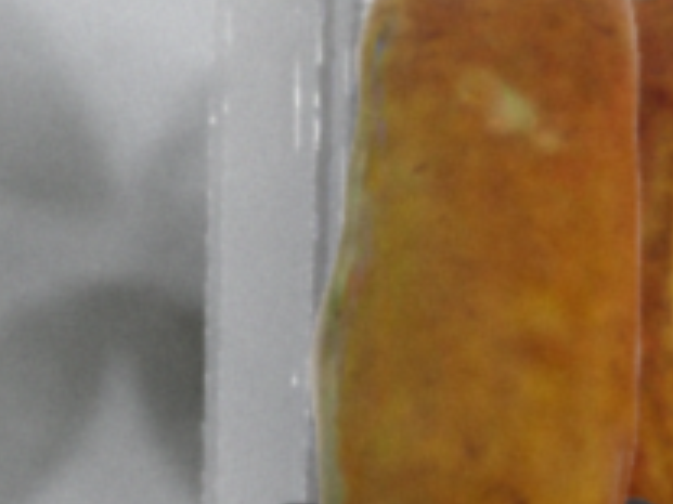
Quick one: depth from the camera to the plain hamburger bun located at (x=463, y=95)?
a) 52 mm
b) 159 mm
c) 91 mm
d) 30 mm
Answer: c) 91 mm
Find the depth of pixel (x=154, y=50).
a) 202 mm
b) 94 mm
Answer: a) 202 mm
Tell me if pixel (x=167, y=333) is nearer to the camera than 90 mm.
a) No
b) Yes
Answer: a) No
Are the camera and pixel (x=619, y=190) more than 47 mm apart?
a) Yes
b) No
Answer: a) Yes
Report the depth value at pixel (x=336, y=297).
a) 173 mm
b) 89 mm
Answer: b) 89 mm
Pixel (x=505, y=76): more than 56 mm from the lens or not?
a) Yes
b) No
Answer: a) Yes
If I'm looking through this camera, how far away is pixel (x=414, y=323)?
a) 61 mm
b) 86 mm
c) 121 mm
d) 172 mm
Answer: b) 86 mm
